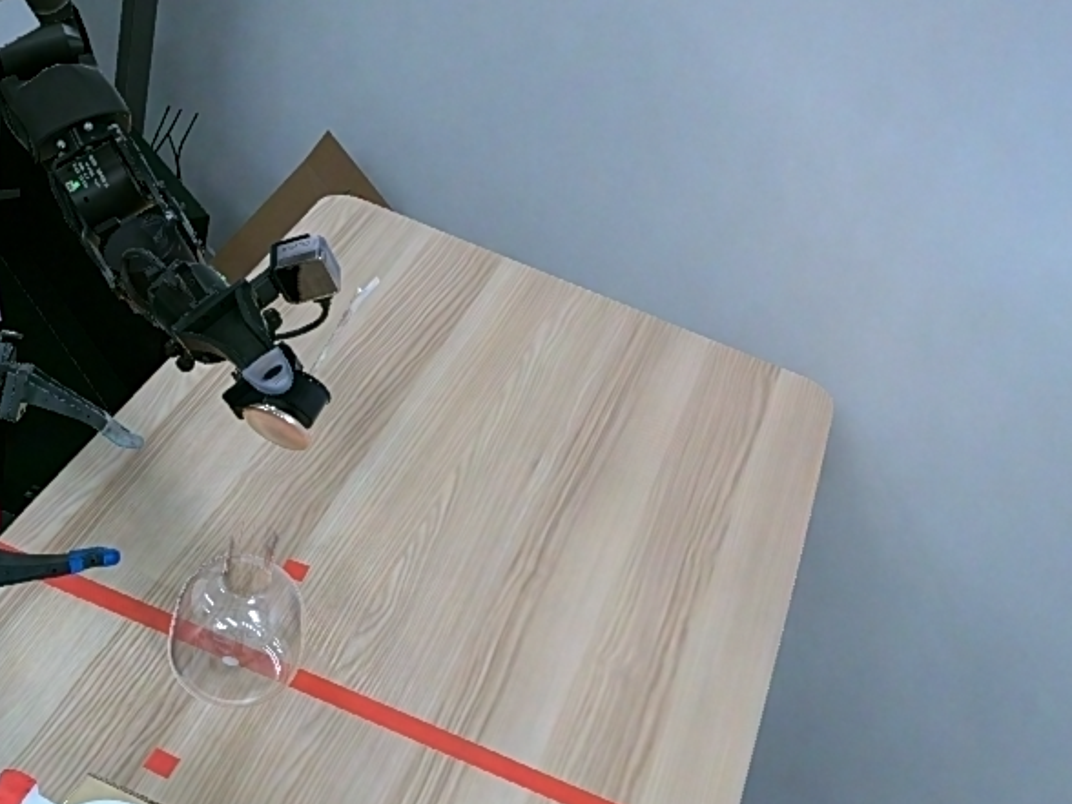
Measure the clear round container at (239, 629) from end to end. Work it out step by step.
Actual size ≈ 13.8 cm
Endpoints: (220, 707), (265, 523)
Size in pixels = √((265 − 220)² + (707 − 523)²) = 189 px
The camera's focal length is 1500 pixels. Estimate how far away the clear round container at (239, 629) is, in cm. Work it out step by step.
Depth = focal length × actual size / size in pixels = 1500 × 13.8 / 189 = 109.5 cm
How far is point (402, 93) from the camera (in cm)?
209.4
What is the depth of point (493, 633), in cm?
121.1
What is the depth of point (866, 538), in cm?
163.7
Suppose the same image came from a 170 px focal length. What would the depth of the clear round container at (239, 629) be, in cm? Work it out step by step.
Depth = focal length × actual size / size in pixels = 170 × 13.8 / 189 = 12.4 cm
